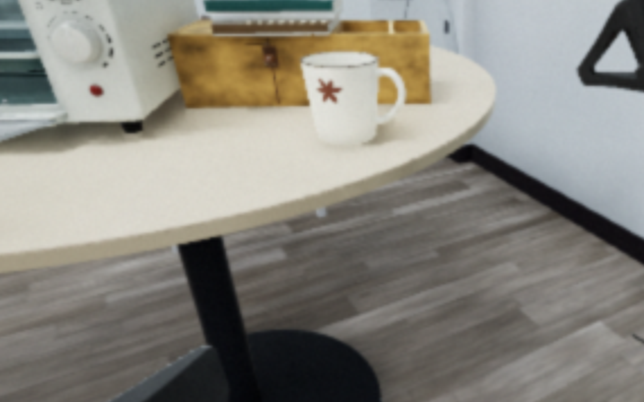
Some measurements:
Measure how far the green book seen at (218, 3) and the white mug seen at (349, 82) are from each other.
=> ~9.2 inches
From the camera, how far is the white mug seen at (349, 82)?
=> ~20.8 inches
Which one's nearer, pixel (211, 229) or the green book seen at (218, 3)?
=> pixel (211, 229)
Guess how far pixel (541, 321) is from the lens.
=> ~51.6 inches
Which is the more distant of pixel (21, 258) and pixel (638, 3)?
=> pixel (21, 258)
